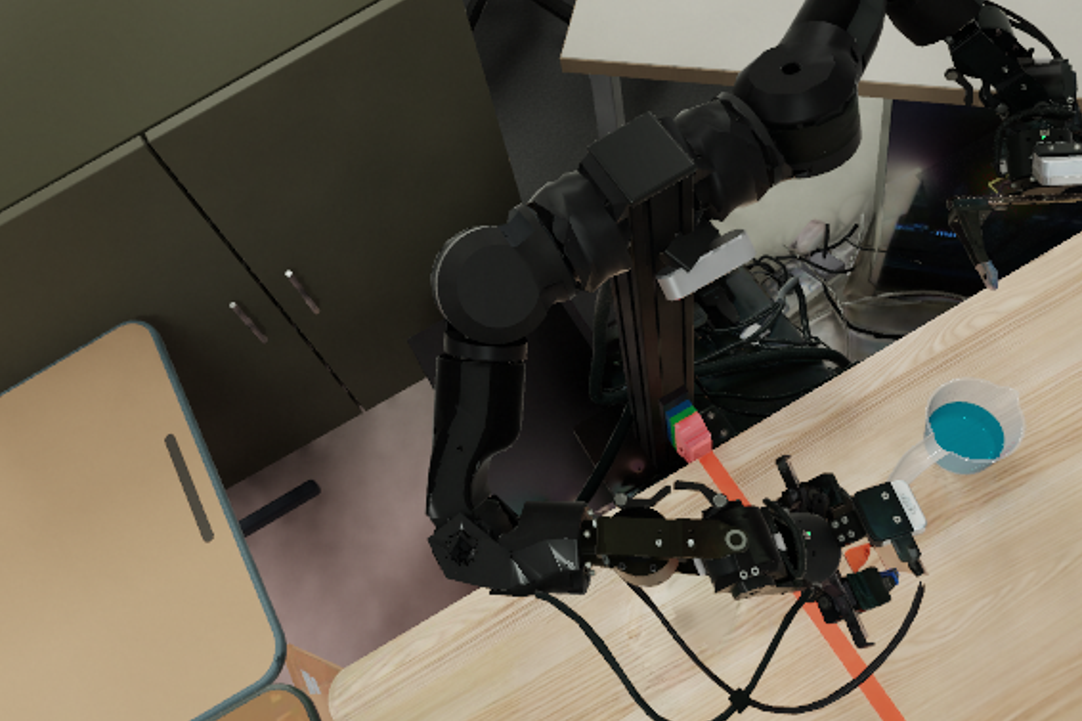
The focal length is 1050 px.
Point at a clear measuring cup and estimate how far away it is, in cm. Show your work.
Position in the image: (960, 429)
Opposite edges: (946, 382), (959, 474)
Size in pixels = √((959 − 946)² + (474 − 382)²) = 93 px
True size ≈ 10.2 cm
Depth = focal length × true size / size in pixels = 1050 × 10.2 / 93 = 115.2 cm
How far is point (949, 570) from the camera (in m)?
1.14
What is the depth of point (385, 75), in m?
1.42
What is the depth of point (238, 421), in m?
1.98
